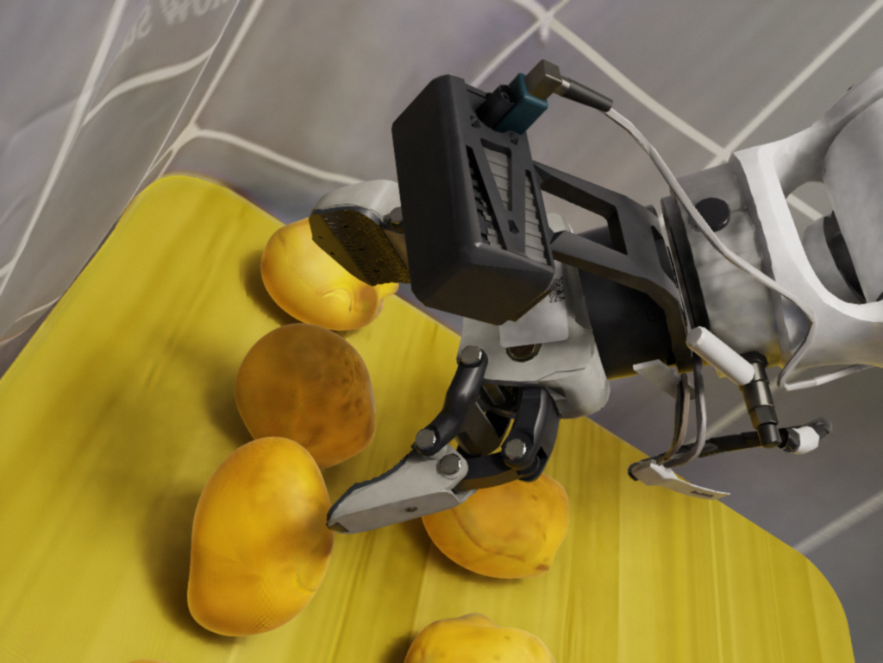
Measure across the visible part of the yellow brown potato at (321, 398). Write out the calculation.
Physical size ≈ 7.7 cm
Endpoints: (242, 362), (375, 423)
Size in the image = √((375 − 242)² + (423 − 362)²) = 146 px
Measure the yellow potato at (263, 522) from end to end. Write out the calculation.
Physical size ≈ 8.5 cm
Endpoints: (255, 634), (270, 436)
Size in the image = √((270 − 255)² + (634 − 436)²) = 199 px
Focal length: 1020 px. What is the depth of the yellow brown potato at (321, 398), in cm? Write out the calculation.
Depth = focal length × physical size ÷ size in the image = 1020 × 7.7 ÷ 146 = 53.8 cm
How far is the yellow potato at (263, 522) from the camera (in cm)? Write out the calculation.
Depth = focal length × physical size ÷ size in the image = 1020 × 8.5 ÷ 199 = 43.6 cm
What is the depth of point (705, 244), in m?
0.34
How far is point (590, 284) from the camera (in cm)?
35.9
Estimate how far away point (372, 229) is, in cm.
41.2
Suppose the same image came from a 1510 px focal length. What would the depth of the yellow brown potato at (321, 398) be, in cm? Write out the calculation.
Depth = focal length × physical size ÷ size in the image = 1510 × 7.7 ÷ 146 = 79.6 cm
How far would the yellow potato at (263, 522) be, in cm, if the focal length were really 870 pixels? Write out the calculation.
Depth = focal length × physical size ÷ size in the image = 870 × 8.5 ÷ 199 = 37.2 cm
